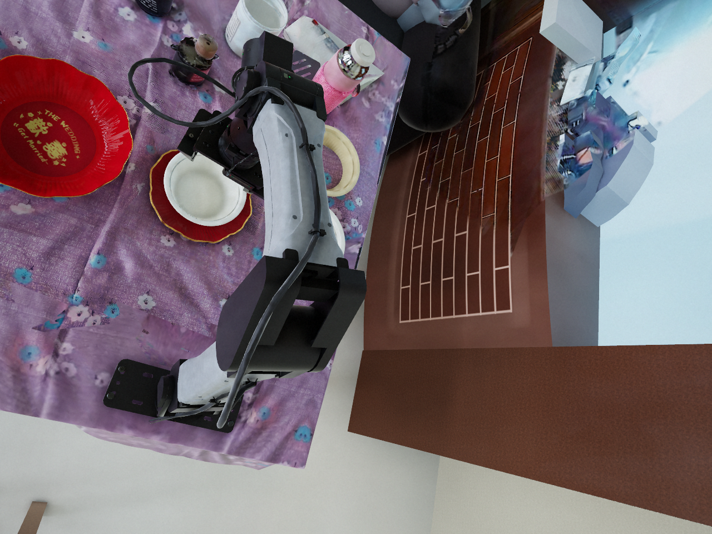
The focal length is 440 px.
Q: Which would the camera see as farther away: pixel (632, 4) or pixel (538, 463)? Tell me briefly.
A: It would be pixel (632, 4).
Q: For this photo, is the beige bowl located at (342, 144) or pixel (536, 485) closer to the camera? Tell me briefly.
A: I'd say the beige bowl located at (342, 144).
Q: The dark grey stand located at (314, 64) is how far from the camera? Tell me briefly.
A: 83 cm.
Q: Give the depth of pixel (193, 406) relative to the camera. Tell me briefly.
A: I'd say 56 cm.
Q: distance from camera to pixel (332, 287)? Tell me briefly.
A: 38 cm or so.
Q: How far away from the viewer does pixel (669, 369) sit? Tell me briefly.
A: Roughly 89 cm from the viewpoint.
